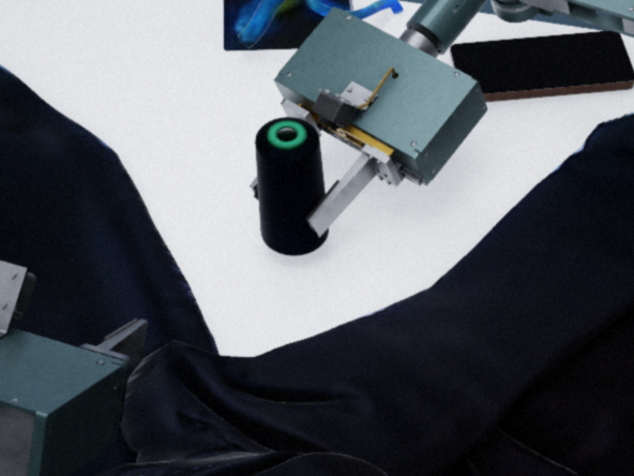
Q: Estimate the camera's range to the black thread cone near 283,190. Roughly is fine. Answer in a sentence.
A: Its depth is about 4 feet.
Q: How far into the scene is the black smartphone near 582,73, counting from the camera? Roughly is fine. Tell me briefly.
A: Approximately 5 feet.
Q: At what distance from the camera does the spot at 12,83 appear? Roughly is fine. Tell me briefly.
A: Roughly 5 feet.
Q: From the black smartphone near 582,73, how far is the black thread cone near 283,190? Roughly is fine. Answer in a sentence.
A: They're about 1 foot apart.
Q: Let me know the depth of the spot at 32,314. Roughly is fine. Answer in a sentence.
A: I'd estimate 4 feet.
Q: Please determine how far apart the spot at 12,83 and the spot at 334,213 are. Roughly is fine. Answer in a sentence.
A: That's roughly 1 foot.
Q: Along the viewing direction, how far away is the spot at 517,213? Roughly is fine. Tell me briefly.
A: Looks like 4 feet.
